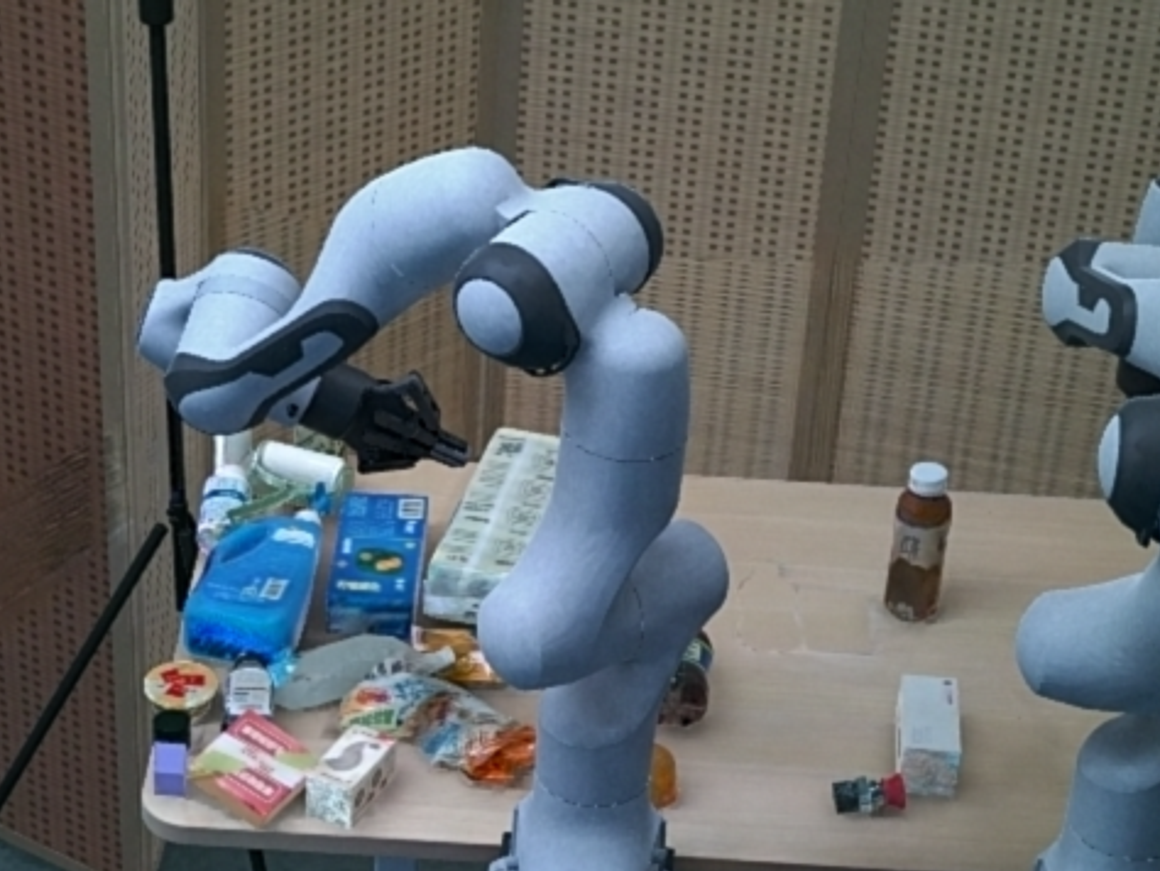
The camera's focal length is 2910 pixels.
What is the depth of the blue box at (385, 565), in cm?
320.4
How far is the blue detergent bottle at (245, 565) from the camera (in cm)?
317.9
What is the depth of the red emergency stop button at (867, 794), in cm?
291.0
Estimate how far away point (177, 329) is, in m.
2.77
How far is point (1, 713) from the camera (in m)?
3.83
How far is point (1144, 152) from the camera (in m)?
3.92
